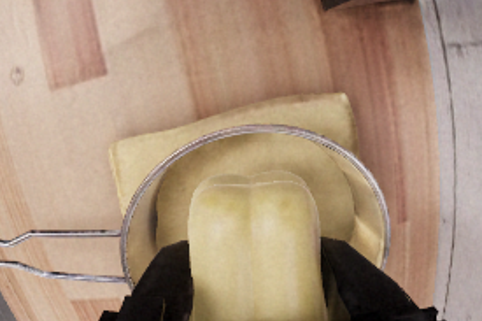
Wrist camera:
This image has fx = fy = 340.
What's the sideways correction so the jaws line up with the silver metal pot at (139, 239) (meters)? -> 0.044 meters left, more or less.
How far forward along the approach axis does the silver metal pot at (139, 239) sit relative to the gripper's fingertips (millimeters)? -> Estimated 16 millimeters.
